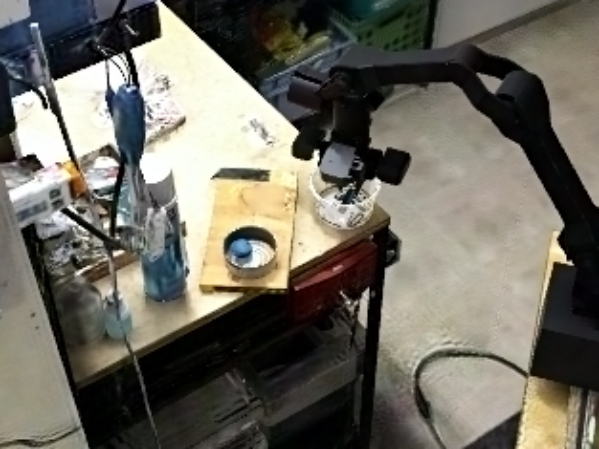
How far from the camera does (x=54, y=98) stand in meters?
1.053

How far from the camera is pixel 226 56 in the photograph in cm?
291.6

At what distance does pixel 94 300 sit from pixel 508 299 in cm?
154.0

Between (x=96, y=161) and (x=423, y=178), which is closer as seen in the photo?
(x=96, y=161)

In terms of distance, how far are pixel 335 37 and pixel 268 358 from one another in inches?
46.68

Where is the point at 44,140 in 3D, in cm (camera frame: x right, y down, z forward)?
(-47.0, -15.5, 179.2)

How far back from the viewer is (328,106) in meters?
1.525

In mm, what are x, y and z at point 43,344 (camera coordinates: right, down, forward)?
(-254, 119, 966)

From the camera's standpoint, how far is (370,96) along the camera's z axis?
4.830 ft

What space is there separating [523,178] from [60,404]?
2220 mm

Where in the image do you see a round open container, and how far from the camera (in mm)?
[251, 234], 1583 mm

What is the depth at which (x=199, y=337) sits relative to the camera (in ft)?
5.183

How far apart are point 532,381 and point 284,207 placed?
49.8 centimetres

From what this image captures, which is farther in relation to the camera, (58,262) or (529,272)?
(529,272)

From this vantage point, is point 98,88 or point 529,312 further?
point 529,312

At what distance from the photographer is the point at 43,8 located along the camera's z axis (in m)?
1.022

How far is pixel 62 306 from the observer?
1.407m

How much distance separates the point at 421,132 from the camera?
10.423 ft
